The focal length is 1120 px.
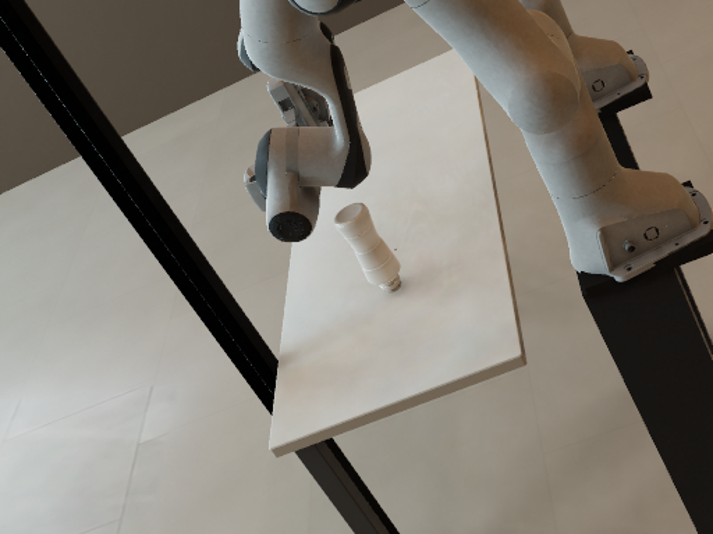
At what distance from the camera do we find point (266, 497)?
290.3 cm

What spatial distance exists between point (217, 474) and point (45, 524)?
0.597 meters

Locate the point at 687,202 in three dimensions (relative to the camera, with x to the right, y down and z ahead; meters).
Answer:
(0.489, -0.096, 1.663)

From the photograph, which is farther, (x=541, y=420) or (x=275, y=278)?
(x=275, y=278)

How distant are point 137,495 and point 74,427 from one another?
1.800 feet

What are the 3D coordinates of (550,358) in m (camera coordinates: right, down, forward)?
(0.484, 0.227, 2.798)

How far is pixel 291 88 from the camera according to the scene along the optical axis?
2048 mm

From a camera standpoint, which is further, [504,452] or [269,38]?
[504,452]

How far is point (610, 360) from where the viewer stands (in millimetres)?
2689

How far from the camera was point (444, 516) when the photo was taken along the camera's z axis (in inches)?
100.53

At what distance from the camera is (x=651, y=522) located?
2273 millimetres

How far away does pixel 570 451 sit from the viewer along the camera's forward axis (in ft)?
8.288

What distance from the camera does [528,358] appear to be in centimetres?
283.7

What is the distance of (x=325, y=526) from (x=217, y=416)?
0.688 metres

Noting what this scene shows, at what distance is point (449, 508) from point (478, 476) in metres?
0.103

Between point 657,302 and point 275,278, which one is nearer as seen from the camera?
point 657,302

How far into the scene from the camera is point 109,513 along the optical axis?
124.86 inches

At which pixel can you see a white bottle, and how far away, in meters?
(366, 245), 1.972 meters
